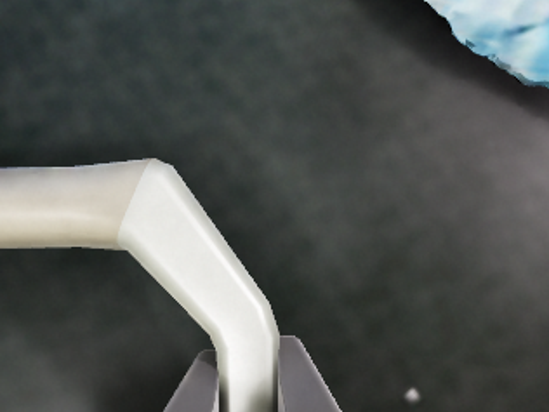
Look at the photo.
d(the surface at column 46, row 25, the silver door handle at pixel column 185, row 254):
7.4 centimeters
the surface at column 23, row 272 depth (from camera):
15.9 centimeters
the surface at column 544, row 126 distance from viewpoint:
16.7 centimeters
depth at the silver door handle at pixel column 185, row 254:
11.8 centimeters
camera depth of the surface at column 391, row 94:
16.7 centimeters
